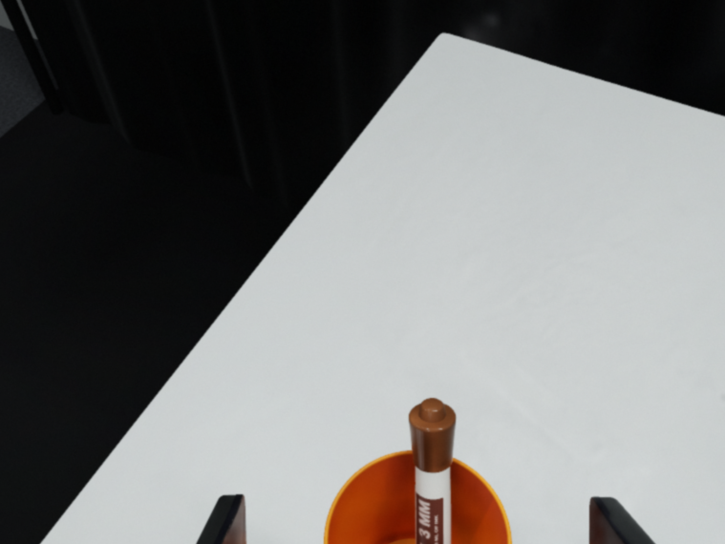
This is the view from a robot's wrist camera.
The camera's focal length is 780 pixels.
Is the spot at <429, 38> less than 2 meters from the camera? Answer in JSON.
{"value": true}
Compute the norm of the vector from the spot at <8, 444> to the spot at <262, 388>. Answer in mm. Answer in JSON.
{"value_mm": 1003}
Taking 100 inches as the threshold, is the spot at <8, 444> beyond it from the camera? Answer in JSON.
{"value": false}
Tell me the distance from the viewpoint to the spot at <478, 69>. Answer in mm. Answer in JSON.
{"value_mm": 912}
